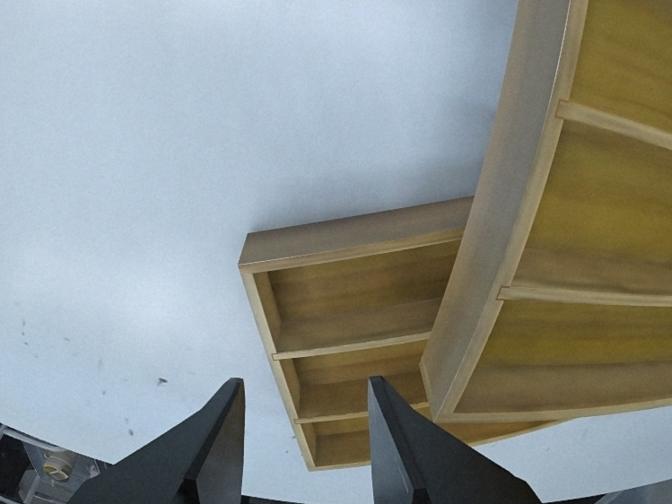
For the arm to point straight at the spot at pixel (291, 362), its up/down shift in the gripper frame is 0.05m down.
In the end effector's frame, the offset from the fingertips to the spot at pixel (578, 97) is 0.11m right, 0.11m up and 0.01m forward.
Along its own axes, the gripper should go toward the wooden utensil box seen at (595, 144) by 0.12m right and 0.10m up.
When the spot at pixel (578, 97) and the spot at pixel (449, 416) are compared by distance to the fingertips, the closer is the spot at pixel (449, 416).
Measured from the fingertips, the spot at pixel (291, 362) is 0.17m away.
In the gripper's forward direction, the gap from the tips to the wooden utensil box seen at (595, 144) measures 0.02m.
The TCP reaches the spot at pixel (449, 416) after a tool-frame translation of 0.06m right, 0.02m down and 0.03m forward.
